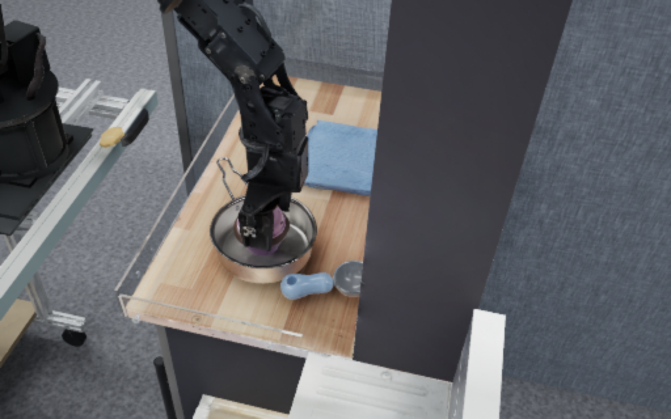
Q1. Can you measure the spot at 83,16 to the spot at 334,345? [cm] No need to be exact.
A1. 191

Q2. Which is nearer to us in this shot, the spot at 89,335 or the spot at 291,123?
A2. spot at 291,123

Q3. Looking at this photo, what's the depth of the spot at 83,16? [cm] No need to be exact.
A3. 215

